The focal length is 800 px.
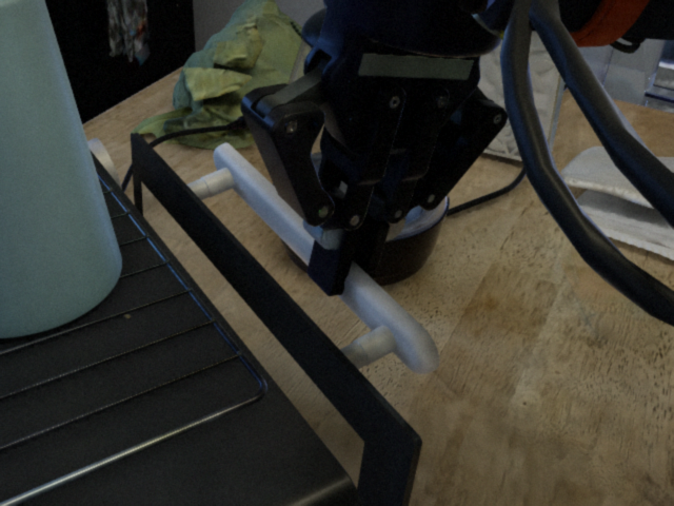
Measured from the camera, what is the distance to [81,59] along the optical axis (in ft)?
6.64

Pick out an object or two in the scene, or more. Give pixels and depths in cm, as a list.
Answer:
- black power cord [510,186]: 83.4 cm
- wire rack [41,491]: 26.6 cm
- black toaster oven [313,440]: 29.2 cm

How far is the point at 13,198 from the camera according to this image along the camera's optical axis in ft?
0.98

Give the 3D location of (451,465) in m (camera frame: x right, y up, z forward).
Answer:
(0.078, -0.145, 0.547)

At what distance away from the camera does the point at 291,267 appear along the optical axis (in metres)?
0.72

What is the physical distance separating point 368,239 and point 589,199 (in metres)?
0.52

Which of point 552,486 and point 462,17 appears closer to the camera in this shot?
point 462,17

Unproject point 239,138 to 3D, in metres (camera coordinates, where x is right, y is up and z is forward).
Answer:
(-0.108, 0.127, 0.894)

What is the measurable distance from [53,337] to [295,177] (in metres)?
0.12

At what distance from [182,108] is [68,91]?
0.63m

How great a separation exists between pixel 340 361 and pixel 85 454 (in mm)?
105

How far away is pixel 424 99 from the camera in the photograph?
33.6 cm

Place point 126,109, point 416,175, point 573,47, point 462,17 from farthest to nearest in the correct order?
point 126,109
point 416,175
point 462,17
point 573,47

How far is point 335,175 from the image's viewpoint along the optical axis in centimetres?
36.5

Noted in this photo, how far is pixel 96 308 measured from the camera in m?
0.34

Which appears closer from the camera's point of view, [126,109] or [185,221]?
[185,221]

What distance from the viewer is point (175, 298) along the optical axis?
352 mm

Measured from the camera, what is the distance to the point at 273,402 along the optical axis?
30.6 centimetres
